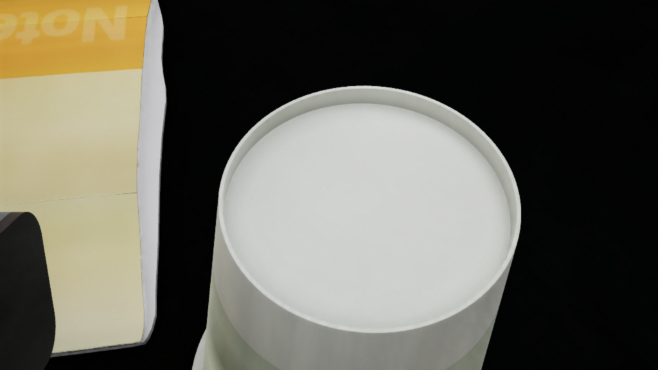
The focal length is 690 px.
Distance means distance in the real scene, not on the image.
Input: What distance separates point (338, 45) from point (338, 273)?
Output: 0.151 m
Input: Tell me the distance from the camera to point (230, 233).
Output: 0.123 m
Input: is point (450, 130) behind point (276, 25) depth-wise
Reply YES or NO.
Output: NO
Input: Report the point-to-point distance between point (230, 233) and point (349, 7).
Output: 0.165 m
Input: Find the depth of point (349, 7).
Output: 0.266 m
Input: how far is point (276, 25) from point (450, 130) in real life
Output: 0.139 m
